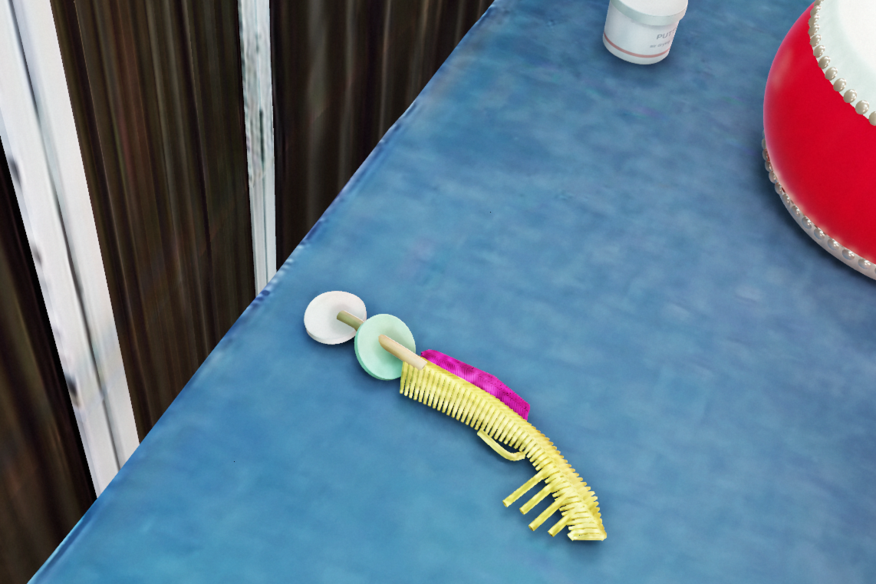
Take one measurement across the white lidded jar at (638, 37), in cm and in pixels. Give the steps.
Real span ~ 5.1 cm
Edges: (604, 27), (670, 46)
Span in pixels = sqrt((670 - 604)**2 + (46 - 27)**2) = 69 px
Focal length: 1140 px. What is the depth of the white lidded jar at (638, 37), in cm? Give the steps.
Distance from the camera = focal length * real span / span in pixels = 1140 * 5.1 / 69 = 84.3 cm
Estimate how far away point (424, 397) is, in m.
0.604
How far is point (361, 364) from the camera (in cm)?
61.2
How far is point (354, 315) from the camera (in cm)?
63.5
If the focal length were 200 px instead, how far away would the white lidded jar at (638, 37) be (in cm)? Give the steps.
Distance from the camera = focal length * real span / span in pixels = 200 * 5.1 / 69 = 14.8 cm
